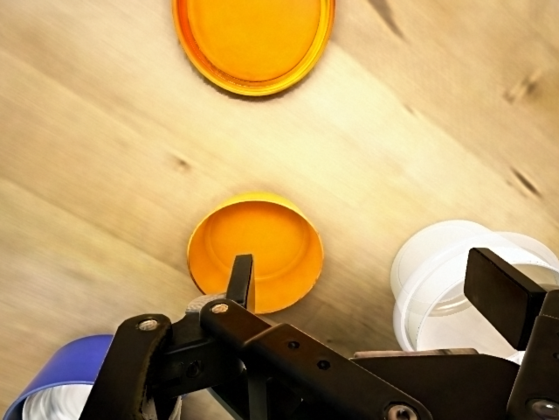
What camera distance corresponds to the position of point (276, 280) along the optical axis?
0.25 metres

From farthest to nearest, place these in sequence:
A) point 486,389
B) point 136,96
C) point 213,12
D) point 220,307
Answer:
point 136,96
point 213,12
point 220,307
point 486,389

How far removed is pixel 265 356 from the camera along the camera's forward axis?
85 mm

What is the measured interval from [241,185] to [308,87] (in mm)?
68

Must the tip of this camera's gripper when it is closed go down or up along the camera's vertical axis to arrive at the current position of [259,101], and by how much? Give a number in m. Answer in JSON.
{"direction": "up", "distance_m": 0.081}

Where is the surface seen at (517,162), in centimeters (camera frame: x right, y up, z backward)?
(14.5, 2.9, -23.4)

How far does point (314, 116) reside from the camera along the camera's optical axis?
21.8 centimetres

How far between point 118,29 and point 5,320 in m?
0.21

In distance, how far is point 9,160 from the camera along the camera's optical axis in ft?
0.72

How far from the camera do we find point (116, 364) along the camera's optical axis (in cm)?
8.6

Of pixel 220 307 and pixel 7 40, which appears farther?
pixel 7 40

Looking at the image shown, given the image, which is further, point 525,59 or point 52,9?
point 525,59

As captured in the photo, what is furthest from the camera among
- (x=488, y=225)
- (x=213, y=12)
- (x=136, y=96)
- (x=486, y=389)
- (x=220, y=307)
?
(x=488, y=225)

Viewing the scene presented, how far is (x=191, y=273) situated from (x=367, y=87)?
0.14 metres

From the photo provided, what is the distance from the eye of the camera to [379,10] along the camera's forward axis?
0.650 ft

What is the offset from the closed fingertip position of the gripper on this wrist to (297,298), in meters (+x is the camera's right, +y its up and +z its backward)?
(-0.021, -0.032, -0.064)

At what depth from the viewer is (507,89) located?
21.7 cm

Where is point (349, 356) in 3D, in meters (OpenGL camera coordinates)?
(0.053, -0.110, -0.289)

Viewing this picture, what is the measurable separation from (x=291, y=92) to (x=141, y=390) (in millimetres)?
171

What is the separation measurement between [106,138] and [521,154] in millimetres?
245

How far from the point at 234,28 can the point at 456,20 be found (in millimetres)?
116

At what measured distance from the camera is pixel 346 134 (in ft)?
0.73

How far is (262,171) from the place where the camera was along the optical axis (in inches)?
9.00

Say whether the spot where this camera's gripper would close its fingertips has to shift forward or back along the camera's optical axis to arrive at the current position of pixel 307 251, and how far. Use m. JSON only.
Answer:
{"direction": "forward", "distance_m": 0.078}

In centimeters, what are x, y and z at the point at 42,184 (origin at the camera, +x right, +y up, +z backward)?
(-13.9, 1.5, -22.5)

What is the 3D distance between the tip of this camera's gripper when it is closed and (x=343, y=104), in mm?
93
